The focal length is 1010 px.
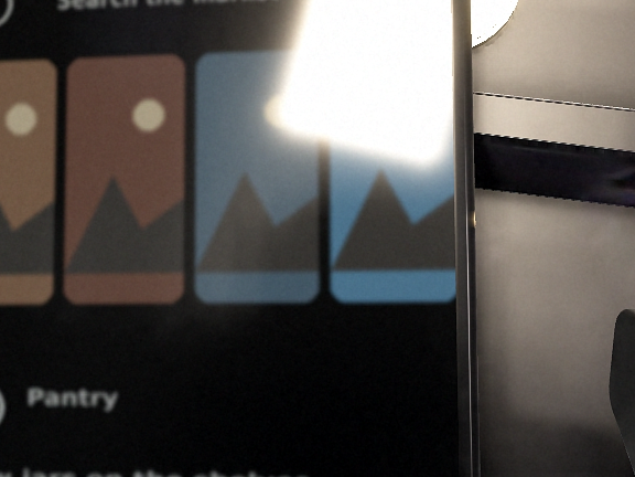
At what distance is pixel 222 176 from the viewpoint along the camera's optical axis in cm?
13.1

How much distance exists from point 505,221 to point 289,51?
4.5cm

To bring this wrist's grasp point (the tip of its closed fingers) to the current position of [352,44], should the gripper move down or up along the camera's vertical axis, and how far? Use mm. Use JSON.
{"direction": "up", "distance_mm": 38}

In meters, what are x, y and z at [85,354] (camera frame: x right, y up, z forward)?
(-0.030, -0.015, 0.131)

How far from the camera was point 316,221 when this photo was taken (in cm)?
12.9

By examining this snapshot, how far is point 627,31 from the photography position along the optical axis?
0.155m

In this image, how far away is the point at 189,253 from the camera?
131 mm

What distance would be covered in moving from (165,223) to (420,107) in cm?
3.6

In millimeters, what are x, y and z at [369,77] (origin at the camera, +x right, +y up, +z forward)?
(7, 21, 130)

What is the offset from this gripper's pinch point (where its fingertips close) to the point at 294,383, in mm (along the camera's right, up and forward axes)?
(8, -6, 23)

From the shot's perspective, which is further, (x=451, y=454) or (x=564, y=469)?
(x=564, y=469)

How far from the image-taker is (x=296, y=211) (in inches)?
5.10

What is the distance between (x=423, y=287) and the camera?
0.127m

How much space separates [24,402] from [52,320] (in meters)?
0.011

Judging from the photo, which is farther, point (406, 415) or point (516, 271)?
point (516, 271)

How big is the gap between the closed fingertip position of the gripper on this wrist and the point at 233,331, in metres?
0.025

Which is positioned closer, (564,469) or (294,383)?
(294,383)

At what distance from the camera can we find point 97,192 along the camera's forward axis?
0.435 ft

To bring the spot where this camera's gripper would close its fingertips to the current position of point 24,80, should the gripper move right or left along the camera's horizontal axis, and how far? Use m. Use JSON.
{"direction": "left", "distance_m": 0.029}

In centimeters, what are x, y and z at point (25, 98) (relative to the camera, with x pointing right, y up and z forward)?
(-3.9, 1.9, 13.5)

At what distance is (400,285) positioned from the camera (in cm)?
12.7

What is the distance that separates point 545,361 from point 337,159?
1.89 inches

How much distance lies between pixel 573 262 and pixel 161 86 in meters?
0.067

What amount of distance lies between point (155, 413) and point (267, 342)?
0.056 ft

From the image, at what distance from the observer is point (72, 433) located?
130 mm
